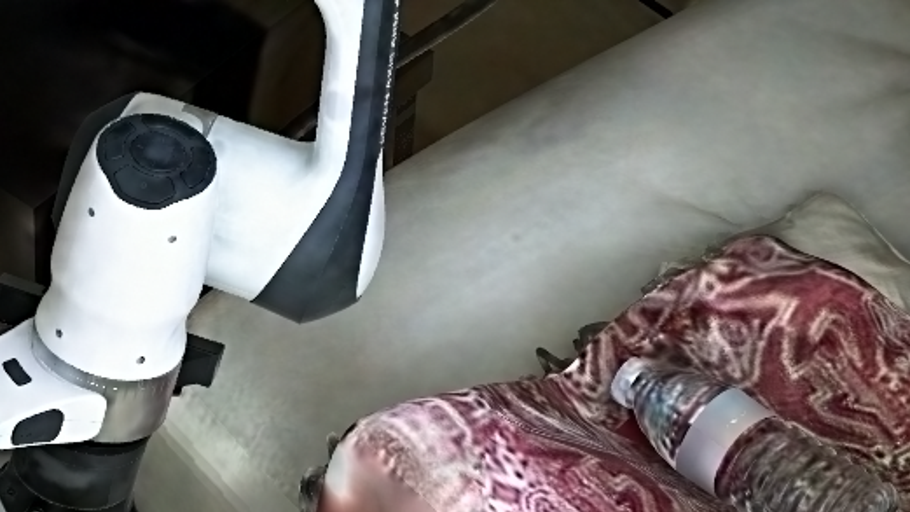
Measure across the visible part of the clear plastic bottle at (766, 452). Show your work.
Real size ≈ 6.1 cm
Edge pixels: (733, 506), (785, 422)
Size in the image = √((785 − 733)² + (506 − 422)²) = 99 px
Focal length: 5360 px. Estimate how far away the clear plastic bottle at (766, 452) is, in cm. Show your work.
Depth = focal length × real size / size in the image = 5360 × 6.1 / 99 = 330.3 cm
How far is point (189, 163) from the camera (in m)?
2.994
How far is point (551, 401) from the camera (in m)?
3.265
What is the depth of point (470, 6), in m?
3.531
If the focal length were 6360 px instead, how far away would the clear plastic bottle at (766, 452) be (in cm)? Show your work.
Depth = focal length × real size / size in the image = 6360 × 6.1 / 99 = 391.9 cm
